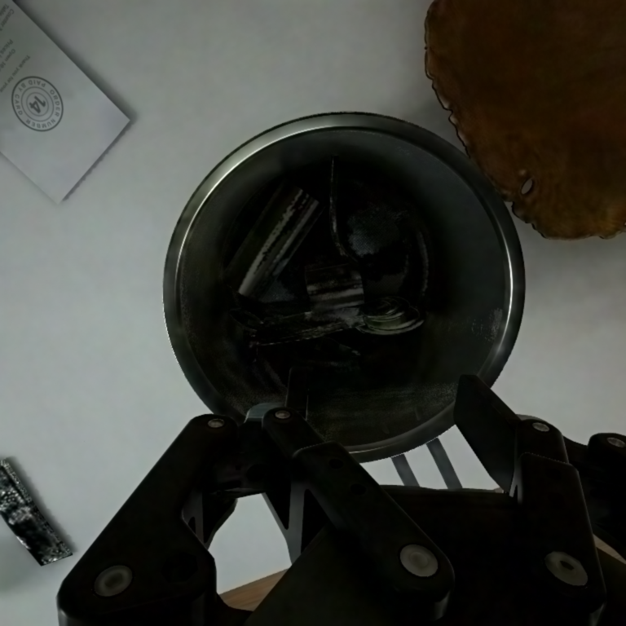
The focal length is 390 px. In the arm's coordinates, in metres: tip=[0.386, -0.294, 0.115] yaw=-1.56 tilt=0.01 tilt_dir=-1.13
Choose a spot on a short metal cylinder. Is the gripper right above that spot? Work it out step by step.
Short metal cylinder: at (349, 292)
Spot straight below the gripper: (349, 314)
Gap right in the picture ~ -0.003 m
Gap up in the picture ~ 0.017 m
Picture right, in the arm's axes = (cos(yaw), sin(yaw)) = (cos(-1.56), sin(-1.56)) = (0.011, -1.000)
Picture up, in the arm's axes = (-sin(yaw), cos(yaw)) = (1.000, 0.011)
Move = gap right * picture right + gap up * picture up = -0.003 * (0.011, -1.000) + 0.017 * (1.000, 0.011) = (0.017, 0.003) m
Goal = tip + move = (0.386, -0.294) + (0.017, 0.003) = (0.403, -0.291) m
Length of the move = sqrt(0.017**2 + 0.003**2) = 0.017 m
Lined up (within 0.02 m)? 0.017 < 0.02, so yes
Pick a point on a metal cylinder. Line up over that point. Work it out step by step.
Metal cylinder: at (283, 225)
Spot straight below the gripper: (349, 314)
Gap right in the picture ~ -0.048 m
Gap up in the picture ~ 0.059 m
Picture right, in the arm's axes = (cos(yaw), sin(yaw)) = (cos(-1.56), sin(-1.56)) = (0.011, -1.000)
Picture up, in the arm's axes = (-sin(yaw), cos(yaw)) = (1.000, 0.011)
Move = gap right * picture right + gap up * picture up = -0.048 * (0.011, -1.000) + 0.059 * (1.000, 0.011) = (0.058, 0.049) m
Goal = tip + move = (0.386, -0.294) + (0.058, 0.049) = (0.444, -0.245) m
Length of the move = sqrt(0.058**2 + 0.049**2) = 0.076 m
Lined up before the move (within 0.02 m)? 0.076 >= 0.02, so no
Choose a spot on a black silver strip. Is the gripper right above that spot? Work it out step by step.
Black silver strip: at (15, 505)
Spot straight below the gripper: (349, 314)
Gap right in the picture ~ -0.270 m
Gap up in the picture ~ -0.192 m
Picture right, in the arm's axes = (cos(yaw), sin(yaw)) = (cos(-1.56), sin(-1.56)) = (0.011, -1.000)
Picture up, in the arm's axes = (-sin(yaw), cos(yaw)) = (1.000, 0.011)
Move = gap right * picture right + gap up * picture up = -0.270 * (0.011, -1.000) + (-0.192) * (1.000, 0.011) = (-0.195, 0.268) m
Goal = tip + move = (0.386, -0.294) + (-0.195, 0.268) = (0.191, -0.026) m
Length of the move = sqrt((-0.195)**2 + 0.268**2) = 0.331 m
Lined up (within 0.02 m)? 0.331 >= 0.02, so no
